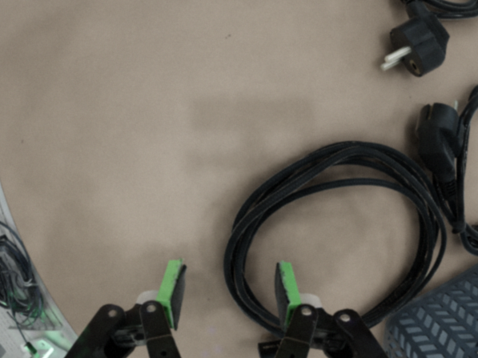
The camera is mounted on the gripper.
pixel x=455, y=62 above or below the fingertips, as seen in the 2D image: above
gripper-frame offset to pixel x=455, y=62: right by 7.5in, up by 6.1in and forward by 1.4in
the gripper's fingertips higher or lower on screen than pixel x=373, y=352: higher
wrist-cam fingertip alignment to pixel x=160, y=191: left by 1.8in and up by 1.8in
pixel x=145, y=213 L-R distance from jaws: left by 2.3in
